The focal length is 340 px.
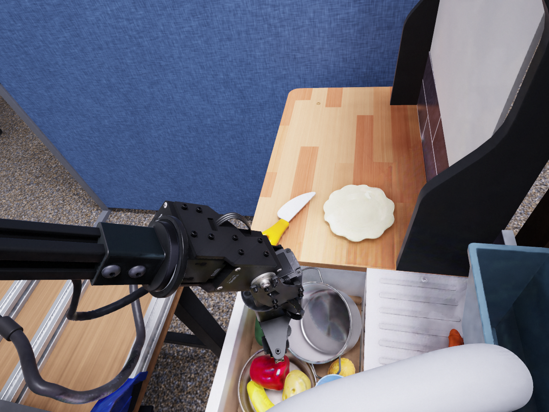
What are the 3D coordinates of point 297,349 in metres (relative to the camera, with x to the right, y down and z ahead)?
(0.029, 0.177, 0.420)

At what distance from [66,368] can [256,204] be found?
0.733 meters

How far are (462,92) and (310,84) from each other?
1.363 feet

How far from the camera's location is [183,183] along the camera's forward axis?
107.0 centimetres

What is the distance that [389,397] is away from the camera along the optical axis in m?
0.120

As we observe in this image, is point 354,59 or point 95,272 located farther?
point 354,59

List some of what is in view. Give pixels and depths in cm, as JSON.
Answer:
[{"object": "knife", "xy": [290, 206], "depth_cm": 49.2}, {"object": "plate", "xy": [347, 214], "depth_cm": 47.2}]

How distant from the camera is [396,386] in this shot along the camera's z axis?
0.122 metres

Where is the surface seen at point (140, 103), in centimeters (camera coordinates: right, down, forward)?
(-33.4, -25.5, 84.4)

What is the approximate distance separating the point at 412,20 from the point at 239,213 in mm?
777

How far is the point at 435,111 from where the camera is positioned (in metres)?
0.458

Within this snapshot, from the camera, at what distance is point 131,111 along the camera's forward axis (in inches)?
34.30

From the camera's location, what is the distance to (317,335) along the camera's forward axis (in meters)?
0.461

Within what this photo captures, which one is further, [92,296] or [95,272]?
[92,296]

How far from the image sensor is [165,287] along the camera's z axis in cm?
19.3

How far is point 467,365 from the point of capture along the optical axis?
0.125 m

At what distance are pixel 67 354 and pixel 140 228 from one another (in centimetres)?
32.6

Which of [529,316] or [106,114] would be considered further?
[106,114]
